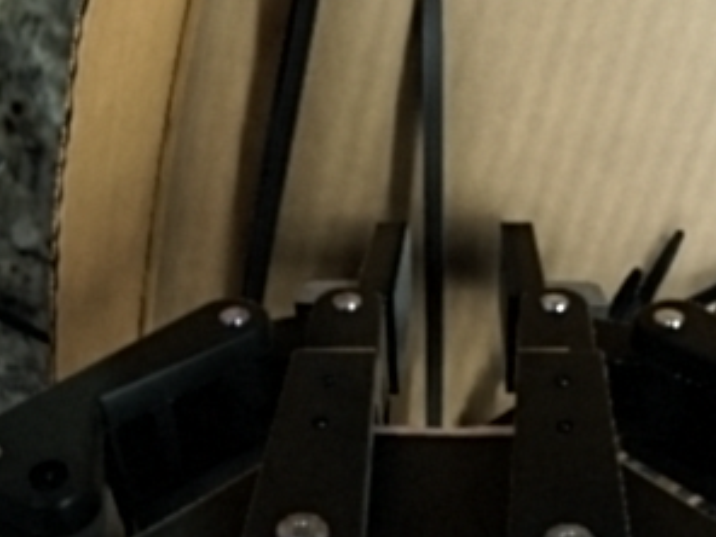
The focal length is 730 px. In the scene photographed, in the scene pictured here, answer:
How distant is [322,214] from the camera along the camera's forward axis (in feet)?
0.564

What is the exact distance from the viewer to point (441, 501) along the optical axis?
0.262 ft

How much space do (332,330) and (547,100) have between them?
0.254ft

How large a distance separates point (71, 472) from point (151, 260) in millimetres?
97

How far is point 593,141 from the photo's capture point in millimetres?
156

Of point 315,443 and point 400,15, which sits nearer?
point 315,443

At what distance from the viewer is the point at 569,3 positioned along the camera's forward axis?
145mm

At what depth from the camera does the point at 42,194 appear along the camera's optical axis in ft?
0.602

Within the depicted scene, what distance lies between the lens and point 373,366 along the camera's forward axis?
0.315 ft

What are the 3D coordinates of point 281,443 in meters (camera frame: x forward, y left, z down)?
(0.082, 0.009, 0.020)

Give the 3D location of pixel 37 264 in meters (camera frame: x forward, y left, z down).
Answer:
(0.192, 0.091, 0.001)

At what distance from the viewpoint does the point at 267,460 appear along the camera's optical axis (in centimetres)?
7.9

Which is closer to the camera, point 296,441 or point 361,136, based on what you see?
point 296,441

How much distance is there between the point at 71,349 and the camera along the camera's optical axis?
154 millimetres

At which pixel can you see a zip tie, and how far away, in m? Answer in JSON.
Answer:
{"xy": [436, 354], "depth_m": 0.171}

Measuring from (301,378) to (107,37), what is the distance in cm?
7.7

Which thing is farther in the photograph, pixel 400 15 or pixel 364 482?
pixel 400 15

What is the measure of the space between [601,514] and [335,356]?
4.3cm
